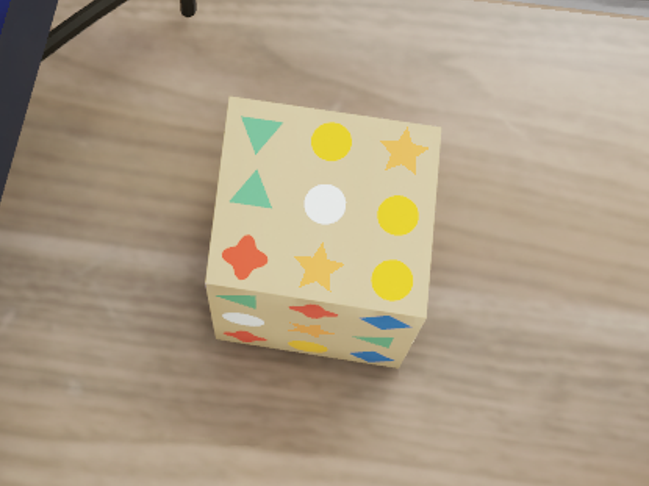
closer to camera (the puzzle cube located at (290,260) vs the point at (591,80)): The puzzle cube located at (290,260).
the point at (329,386) observed depth: 328 mm.
nearer to lens (the point at (554,7) / the point at (290,235)): The point at (290,235).
distance camera to the point at (401,27): 355 mm.
the point at (605,110) distance from viewpoint: 348 mm.
